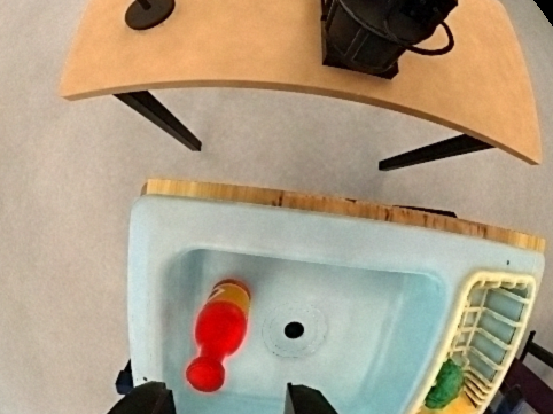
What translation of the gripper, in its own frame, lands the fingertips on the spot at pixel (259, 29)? right by 1.0 in, up by 11.4 in and forward by 7.0 in
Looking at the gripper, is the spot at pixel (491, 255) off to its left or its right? right
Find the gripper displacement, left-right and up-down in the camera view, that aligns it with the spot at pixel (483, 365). right by 10.9 in and down by 3.7 in
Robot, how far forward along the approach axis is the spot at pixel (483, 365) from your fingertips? 3.3 in
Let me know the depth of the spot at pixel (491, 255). 5.3 in
